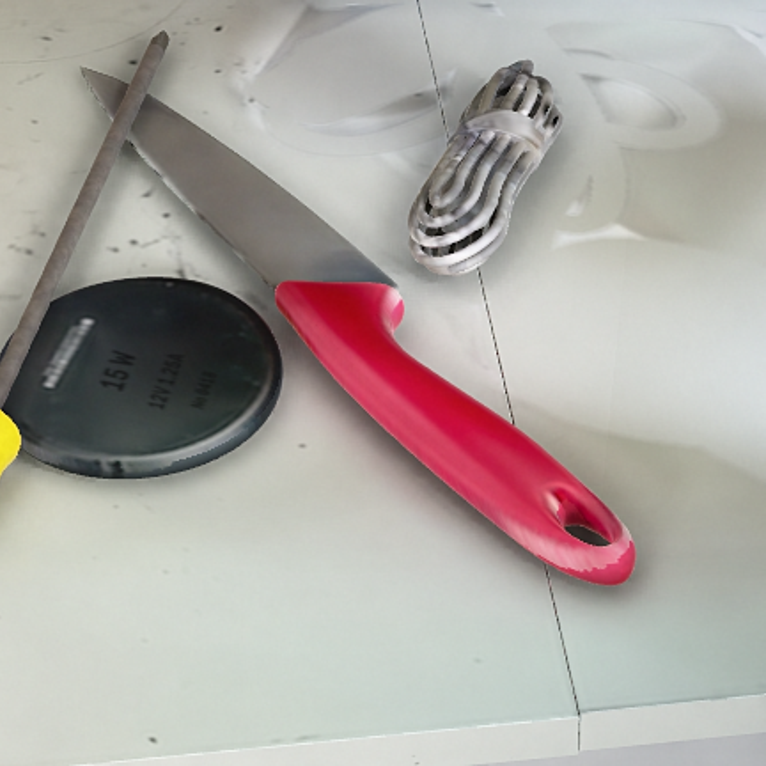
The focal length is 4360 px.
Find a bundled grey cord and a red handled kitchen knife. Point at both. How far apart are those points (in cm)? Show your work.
Bundled grey cord: pixel (499, 146), depth ≈ 133.9 cm
Red handled kitchen knife: pixel (531, 479), depth ≈ 123.2 cm
Gap in the image plane ≈ 10.0 cm
Depth gap = 133.9 - 123.2 = 10.7 cm
Straight-line distance = √(gap in the image plane² + depth gap²) = √(10.0² + 10.7²) = 14.6 cm
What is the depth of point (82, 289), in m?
1.32
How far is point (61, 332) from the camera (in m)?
1.30
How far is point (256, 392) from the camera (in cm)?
127.9
